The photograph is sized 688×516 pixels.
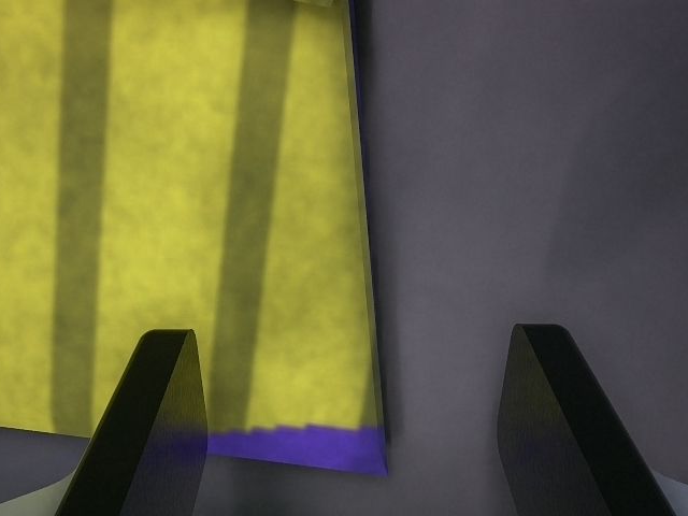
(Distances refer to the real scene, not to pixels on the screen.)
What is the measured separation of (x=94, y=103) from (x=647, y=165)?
8.8cm

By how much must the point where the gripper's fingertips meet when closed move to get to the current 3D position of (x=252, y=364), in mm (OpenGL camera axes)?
(-16, -2, -15)

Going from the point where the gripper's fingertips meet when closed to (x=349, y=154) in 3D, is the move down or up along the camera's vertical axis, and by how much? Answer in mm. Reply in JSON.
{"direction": "up", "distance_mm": 31}

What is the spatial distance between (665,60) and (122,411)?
9.5 centimetres

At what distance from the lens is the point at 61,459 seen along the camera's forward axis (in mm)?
113

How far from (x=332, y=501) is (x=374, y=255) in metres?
0.05

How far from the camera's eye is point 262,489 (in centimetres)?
11.5

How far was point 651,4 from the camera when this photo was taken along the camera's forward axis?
0.10 m

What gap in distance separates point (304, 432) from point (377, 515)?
0.03 m

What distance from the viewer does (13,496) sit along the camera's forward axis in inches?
4.53

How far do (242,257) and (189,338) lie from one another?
22 mm

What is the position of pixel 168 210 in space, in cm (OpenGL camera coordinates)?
(-2.7, 0.7, -9.3)

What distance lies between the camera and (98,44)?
8.7cm

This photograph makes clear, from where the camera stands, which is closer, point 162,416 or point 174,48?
point 162,416

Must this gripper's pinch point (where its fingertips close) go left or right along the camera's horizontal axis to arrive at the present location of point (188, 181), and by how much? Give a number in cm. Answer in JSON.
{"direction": "left", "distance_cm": 2.5}

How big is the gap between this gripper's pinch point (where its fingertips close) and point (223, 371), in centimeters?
2.6

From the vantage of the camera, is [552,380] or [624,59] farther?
[624,59]

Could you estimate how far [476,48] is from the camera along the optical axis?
0.320 feet

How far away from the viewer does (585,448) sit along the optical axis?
0.189 feet

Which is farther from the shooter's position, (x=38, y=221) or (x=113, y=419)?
(x=38, y=221)

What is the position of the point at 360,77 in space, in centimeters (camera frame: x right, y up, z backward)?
(0.3, 2.9, -9.8)

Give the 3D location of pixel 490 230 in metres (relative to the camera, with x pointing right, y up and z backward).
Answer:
(0.025, 0.005, -0.104)

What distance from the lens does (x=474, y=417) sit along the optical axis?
0.11 meters

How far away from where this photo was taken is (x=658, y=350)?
11.0cm

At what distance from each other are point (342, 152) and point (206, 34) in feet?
0.08
